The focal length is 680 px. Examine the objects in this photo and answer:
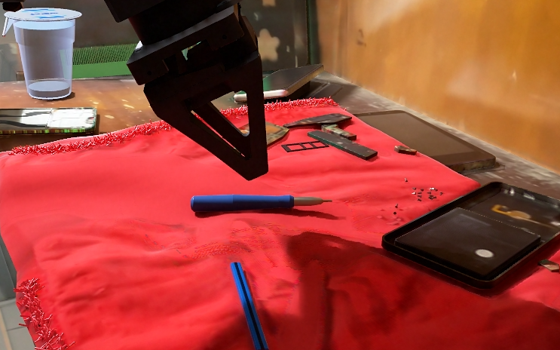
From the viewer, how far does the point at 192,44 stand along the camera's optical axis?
1.186 ft

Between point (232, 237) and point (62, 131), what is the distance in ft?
0.971

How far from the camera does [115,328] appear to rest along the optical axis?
360mm

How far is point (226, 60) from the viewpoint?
38.8 centimetres

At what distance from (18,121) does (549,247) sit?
1.652 ft

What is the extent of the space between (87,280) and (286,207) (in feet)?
0.493

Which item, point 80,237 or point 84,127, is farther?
point 84,127

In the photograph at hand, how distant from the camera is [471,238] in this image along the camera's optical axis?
451 millimetres

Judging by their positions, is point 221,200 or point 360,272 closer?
point 360,272

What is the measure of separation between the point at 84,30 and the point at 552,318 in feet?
2.197

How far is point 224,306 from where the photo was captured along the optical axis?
372mm

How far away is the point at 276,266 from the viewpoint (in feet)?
1.357

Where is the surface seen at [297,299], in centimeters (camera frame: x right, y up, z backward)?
(1.0, -7.0, -38.2)

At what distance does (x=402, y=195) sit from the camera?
512 mm

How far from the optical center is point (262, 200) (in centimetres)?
47.9

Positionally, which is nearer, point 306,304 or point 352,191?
point 306,304

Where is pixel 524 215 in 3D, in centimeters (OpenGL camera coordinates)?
(17.9, -3.0, -49.9)
